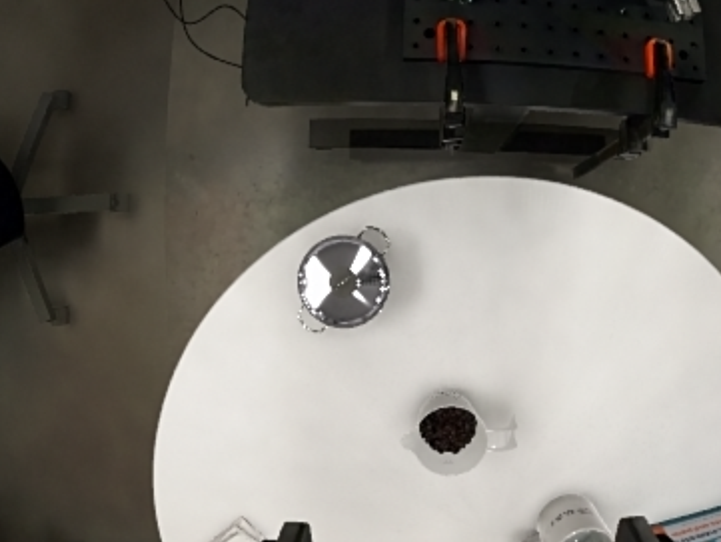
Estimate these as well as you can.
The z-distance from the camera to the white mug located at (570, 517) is 61.5 cm.
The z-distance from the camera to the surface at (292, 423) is 70.3 cm.
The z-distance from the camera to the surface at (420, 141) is 132.4 cm.
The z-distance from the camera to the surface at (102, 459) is 153.3 cm.
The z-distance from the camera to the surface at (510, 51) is 50.2 cm.
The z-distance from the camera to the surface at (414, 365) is 68.4 cm.
